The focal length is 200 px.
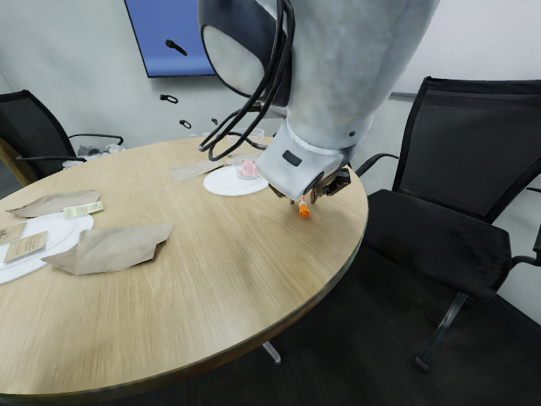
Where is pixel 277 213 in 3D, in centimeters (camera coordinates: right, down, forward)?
(1.4, 2.2, 40.0)

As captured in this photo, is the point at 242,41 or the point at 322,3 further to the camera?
the point at 242,41

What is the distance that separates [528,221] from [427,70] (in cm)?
79.4

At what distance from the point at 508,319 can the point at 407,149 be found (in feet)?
2.861

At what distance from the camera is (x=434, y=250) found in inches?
25.52

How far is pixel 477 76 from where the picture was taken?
80.1cm

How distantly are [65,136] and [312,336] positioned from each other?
6.817ft

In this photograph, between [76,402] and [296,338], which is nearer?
[76,402]

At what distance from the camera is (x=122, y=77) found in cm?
154.2

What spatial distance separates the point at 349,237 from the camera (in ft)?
1.109

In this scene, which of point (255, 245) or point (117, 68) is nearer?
point (255, 245)

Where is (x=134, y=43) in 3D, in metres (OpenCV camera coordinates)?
(-1.017, -1.190, 1.463)

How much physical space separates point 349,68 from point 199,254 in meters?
0.303

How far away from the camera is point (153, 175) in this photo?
57.9cm

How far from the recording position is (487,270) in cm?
58.3

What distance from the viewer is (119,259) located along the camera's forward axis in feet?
1.004

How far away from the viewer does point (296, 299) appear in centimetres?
24.8
